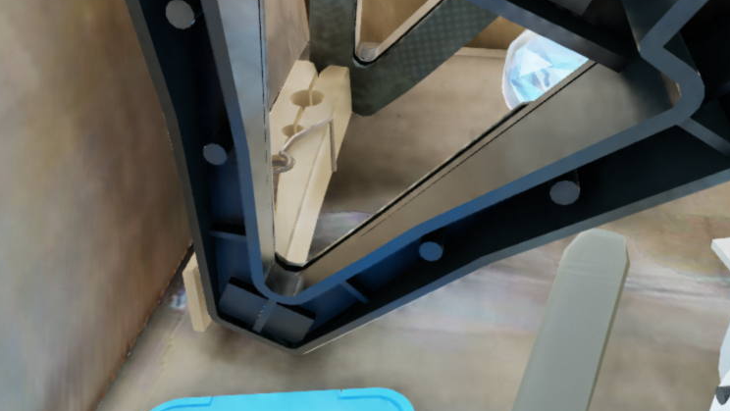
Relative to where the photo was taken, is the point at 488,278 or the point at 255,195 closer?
the point at 255,195

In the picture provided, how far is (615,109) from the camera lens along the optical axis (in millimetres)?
64

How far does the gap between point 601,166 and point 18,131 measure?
65 mm

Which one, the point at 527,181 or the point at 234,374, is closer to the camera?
the point at 527,181

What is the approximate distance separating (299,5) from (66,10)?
10.8 cm

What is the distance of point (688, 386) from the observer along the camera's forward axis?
0.356 ft

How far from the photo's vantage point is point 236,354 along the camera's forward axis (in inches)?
4.44

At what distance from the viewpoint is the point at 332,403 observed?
9.0 centimetres

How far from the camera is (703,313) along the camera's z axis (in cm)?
12.0

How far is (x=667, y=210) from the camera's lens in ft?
0.468

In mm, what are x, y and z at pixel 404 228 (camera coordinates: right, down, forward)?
(4, 2, 83)

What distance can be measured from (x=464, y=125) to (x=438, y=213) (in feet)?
0.306

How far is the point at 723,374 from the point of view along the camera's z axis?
8.5 centimetres

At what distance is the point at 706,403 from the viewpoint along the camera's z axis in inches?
4.18

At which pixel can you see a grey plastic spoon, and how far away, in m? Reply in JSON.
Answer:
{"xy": [599, 267], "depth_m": 0.124}

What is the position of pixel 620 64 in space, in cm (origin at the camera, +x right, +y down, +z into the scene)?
(2.2, -1.2, 6.7)

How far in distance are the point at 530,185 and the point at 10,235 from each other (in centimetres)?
5.8

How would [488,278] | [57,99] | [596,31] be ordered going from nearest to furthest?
[596,31] < [57,99] < [488,278]
